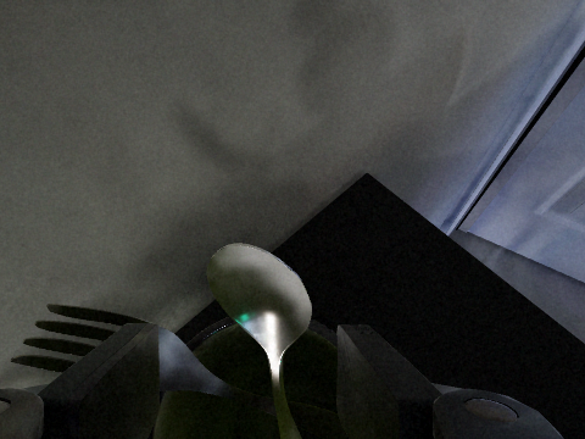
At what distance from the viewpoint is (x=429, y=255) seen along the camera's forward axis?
26.4cm

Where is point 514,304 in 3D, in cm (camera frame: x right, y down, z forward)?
(13.7, 5.3, 24.5)

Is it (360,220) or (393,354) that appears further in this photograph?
(360,220)

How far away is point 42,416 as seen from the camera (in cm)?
4.1

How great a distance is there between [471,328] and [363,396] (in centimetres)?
20.2

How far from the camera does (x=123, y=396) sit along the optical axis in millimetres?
62

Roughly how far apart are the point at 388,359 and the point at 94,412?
47 millimetres

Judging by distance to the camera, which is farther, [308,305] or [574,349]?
[574,349]

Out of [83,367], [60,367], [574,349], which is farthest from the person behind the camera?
[574,349]

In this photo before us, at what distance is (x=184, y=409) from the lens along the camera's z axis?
18.0 centimetres

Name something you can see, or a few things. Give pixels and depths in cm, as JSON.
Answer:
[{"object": "silver spoon", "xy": [272, 282], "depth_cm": 12.9}]

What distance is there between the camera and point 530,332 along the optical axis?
238 mm

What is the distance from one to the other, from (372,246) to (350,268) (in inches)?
0.89

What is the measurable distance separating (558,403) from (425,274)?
0.310 ft

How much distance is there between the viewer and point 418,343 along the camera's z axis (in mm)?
240

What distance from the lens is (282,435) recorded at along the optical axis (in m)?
0.180

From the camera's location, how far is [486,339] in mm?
238

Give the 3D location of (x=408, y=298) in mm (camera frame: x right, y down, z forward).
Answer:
(76, 52, 252)
